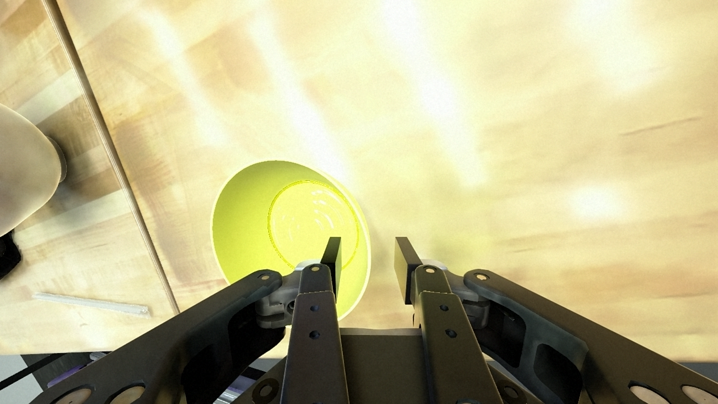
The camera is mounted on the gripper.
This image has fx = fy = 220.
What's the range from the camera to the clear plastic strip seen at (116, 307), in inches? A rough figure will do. 11in
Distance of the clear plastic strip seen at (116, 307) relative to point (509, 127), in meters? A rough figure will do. 0.47m
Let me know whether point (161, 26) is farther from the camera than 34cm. no
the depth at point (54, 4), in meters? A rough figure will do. 0.22m
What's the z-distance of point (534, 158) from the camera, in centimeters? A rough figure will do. 14cm
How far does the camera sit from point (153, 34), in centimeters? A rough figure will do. 19cm
